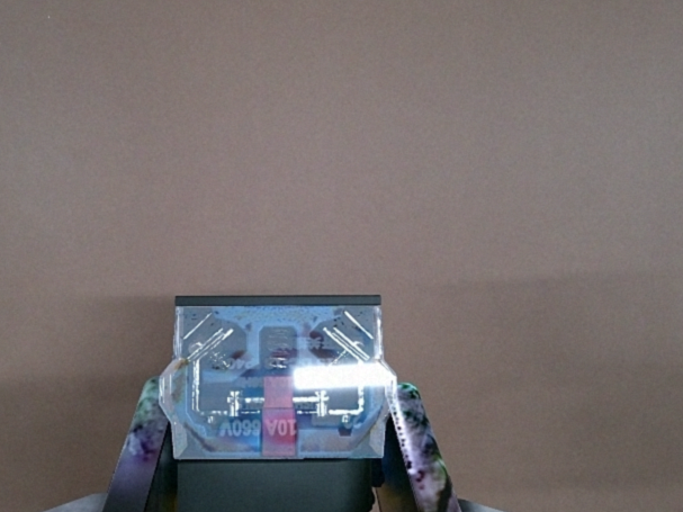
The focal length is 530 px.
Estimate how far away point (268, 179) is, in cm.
19.5
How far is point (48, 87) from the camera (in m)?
0.191
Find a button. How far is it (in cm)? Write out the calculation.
Position in the image: (298, 448)
Edges: (180, 459), (381, 459)
Size in pixels = 381 − 180 = 201 px
True size ≈ 3.4 cm
Depth = focal length × true size ÷ size in pixels = 530 × 3.4 ÷ 201 = 9.0 cm
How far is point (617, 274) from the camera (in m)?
0.197
